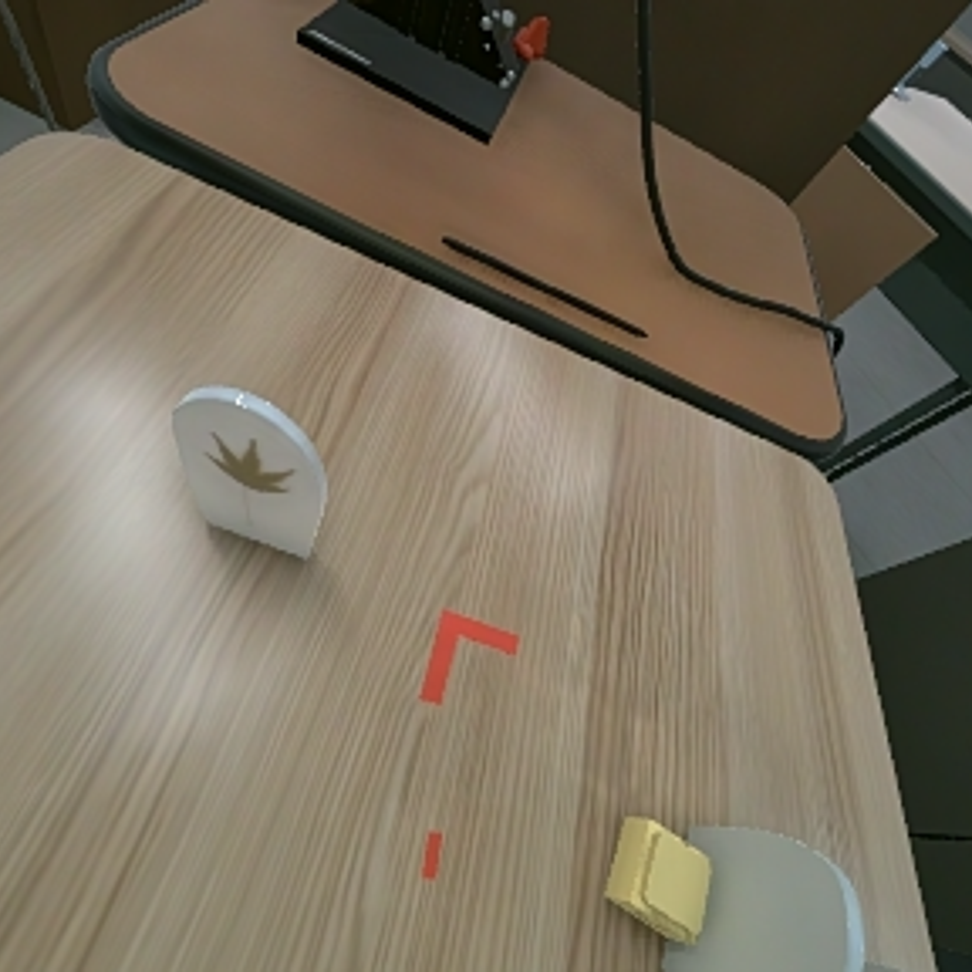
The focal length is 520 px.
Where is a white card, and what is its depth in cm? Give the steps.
Pixel: (231, 460)
Edge pixels: (176, 438), (327, 494)
Span in the image = √((327 − 176)² + (494 − 438)²) = 161 px
Physical span ≈ 5.8 cm
Distance from the camera = focal length × physical span / span in the image = 520 × 5.8 / 161 = 18.7 cm
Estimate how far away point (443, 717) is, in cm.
23.5
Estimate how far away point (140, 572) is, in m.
0.221
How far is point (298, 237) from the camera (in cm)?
35.0
